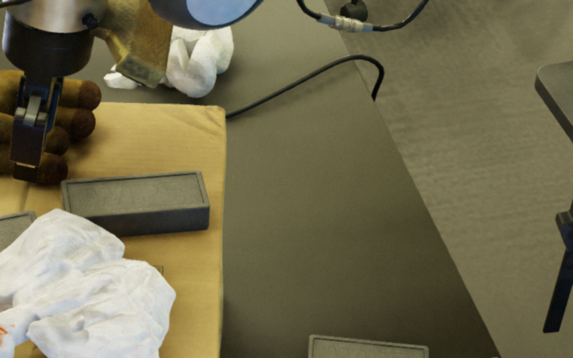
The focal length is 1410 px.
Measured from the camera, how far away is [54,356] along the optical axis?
1081mm

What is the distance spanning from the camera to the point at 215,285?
47.20 inches

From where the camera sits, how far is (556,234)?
8.859 feet

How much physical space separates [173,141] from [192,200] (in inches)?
4.48

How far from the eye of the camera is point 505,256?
264.8 cm

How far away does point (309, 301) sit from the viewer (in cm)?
154.4

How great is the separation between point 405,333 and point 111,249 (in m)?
0.465

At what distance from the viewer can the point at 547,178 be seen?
9.249 ft

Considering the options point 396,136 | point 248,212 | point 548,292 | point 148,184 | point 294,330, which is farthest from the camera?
point 396,136

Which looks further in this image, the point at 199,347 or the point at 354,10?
the point at 354,10

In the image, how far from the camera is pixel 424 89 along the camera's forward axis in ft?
9.878

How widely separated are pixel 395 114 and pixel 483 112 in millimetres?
187

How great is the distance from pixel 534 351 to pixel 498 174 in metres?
0.464

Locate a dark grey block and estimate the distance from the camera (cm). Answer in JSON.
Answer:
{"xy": [112, 201], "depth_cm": 122.6}

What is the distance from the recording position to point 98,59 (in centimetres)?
184.4

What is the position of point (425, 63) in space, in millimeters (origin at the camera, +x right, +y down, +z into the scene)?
(305, -254, 3081)

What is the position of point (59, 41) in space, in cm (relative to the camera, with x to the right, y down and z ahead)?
(-18.6, -11.3, 115.4)

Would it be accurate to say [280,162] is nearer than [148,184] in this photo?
No
